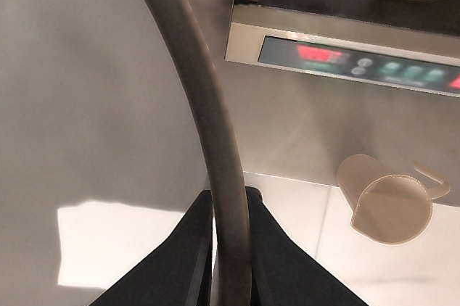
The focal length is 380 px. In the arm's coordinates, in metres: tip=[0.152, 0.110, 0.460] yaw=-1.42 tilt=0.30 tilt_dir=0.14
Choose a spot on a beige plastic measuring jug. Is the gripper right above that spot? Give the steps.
Beige plastic measuring jug: at (366, 186)
Where the gripper would land: (225, 76)
Offset right in the image ≈ 0.172 m
Offset up in the image ≈ -0.123 m
Image right, in the arm's axes = (cos(yaw), sin(yaw)) = (cos(-1.42), sin(-1.42)) = (0.150, -0.989)
Image up, in the arm's axes = (-sin(yaw), cos(yaw)) = (0.989, 0.150)
Move = offset right × image right + offset up × image up = 0.172 × (0.150, -0.989) + (-0.123) × (0.989, 0.150) = (-0.096, -0.189) m
Target = tip + move = (0.152, 0.110) + (-0.096, -0.189) = (0.056, -0.079) m
Distance to move = √((-0.096)² + (-0.189)²) = 0.212 m
Lined up (within 0.02 m)? 0.212 ≥ 0.02, so no
